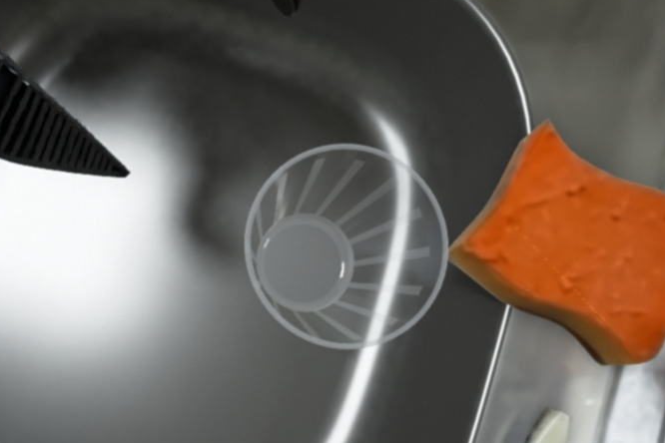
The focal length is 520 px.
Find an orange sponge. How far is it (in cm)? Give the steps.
Pixel: (621, 250)
Opposite edges: (542, 318), (630, 181)
Apparent size = √((630 - 542)² + (318 - 181)²) = 163 px
Actual size ≈ 7.2 cm
Distance = focal length × actual size / apparent size = 520 × 7.2 / 163 = 23.0 cm
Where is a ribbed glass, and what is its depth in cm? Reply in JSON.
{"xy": [310, 279], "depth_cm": 35.2}
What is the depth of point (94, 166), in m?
0.19
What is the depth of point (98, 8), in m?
0.35
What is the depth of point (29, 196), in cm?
34.2
